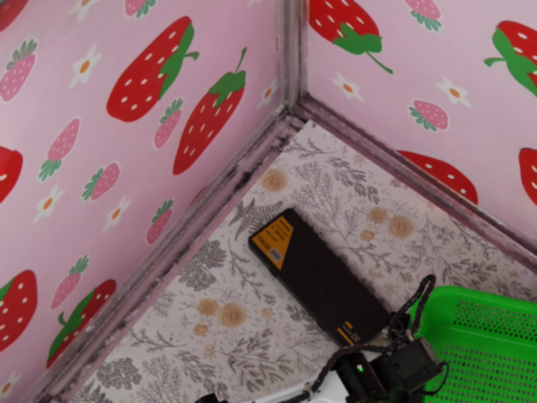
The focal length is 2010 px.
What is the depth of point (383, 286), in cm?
314.4
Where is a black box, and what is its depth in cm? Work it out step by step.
Location: (348, 322)
Edge pixels: (266, 224), (373, 340)
Apparent size = √((373 - 266)² + (340 - 224)²) = 158 px
True size ≈ 25.4 cm
Depth = focal length × true size / apparent size = 2010 × 25.4 / 158 = 323.1 cm
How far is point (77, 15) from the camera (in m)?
2.466
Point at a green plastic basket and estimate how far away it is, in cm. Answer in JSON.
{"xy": [441, 333], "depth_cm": 310.5}
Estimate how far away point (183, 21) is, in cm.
275.3
